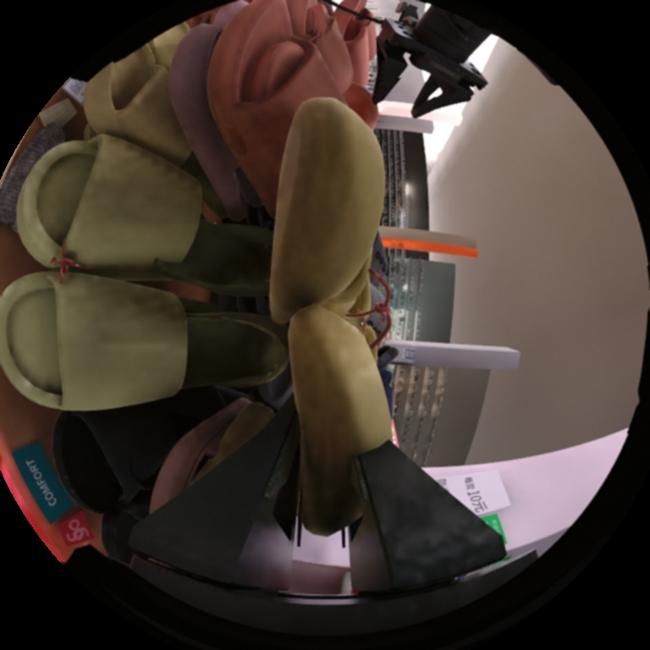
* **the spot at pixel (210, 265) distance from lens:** 236 mm.
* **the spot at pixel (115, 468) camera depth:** 128 mm.
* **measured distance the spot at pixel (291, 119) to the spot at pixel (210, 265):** 170 mm.
